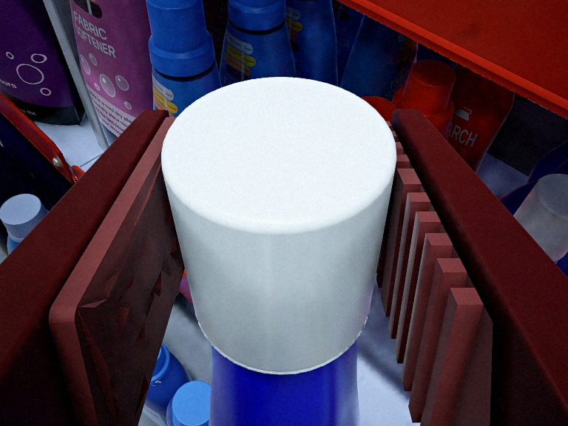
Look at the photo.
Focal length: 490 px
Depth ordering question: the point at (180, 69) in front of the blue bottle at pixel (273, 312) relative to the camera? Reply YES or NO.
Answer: NO
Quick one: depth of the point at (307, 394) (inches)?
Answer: Roughly 3.1 in.
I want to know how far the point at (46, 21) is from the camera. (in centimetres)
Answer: Looks like 40.9 cm.
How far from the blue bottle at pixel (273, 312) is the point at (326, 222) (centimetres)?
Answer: I'd say 1.6 cm.
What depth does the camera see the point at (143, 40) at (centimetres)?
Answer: Its depth is about 32.6 cm.
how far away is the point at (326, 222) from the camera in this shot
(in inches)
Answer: Around 1.9 in.
